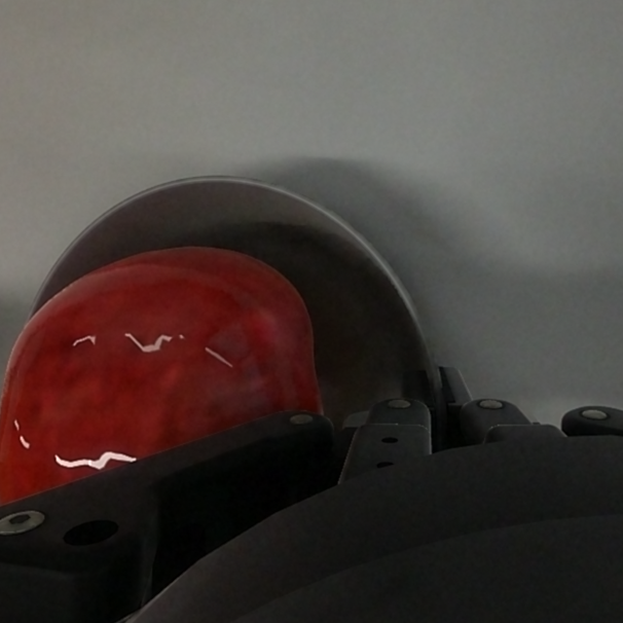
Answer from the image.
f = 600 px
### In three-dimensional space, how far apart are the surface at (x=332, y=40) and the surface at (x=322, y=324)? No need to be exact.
roughly 9cm

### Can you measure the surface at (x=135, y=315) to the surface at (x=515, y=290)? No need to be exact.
roughly 11cm

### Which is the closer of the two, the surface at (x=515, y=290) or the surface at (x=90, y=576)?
the surface at (x=90, y=576)

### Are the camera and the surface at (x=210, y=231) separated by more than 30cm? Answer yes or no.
no

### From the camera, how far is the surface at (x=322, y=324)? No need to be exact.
roughly 20cm

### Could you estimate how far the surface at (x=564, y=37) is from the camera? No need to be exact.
roughly 16cm

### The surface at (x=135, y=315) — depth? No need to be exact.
roughly 14cm

